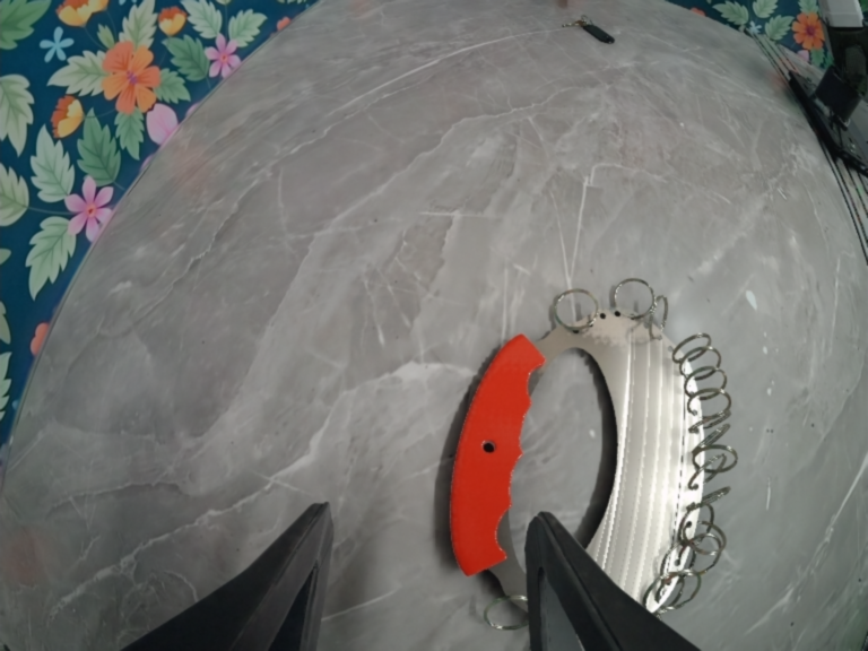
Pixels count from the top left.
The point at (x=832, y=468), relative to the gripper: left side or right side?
right
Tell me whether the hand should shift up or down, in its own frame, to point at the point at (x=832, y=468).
down
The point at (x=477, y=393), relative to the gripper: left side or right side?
right
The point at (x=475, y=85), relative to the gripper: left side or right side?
right
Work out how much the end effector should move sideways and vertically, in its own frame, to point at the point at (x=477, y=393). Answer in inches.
0.8 to the right; 0.6 down
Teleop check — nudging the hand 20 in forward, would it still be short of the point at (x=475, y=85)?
no
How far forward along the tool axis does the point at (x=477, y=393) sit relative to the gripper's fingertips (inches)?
3.5
